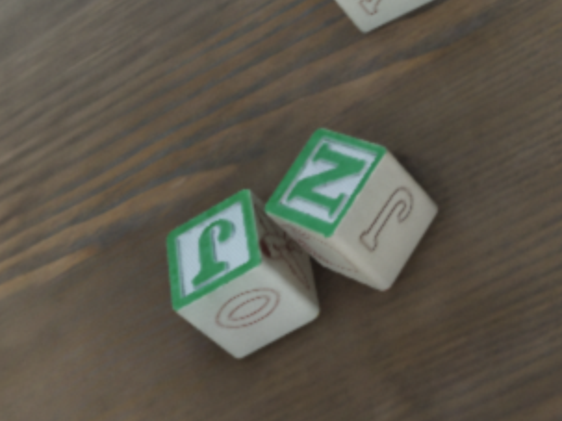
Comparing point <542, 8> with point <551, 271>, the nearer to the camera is point <551, 271>.
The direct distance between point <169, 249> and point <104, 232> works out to 0.080 m.
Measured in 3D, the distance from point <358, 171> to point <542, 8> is 0.086 m.
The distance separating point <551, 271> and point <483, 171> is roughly 0.043 m.
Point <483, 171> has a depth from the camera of 0.340 m.
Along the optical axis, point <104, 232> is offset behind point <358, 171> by 0.102 m.
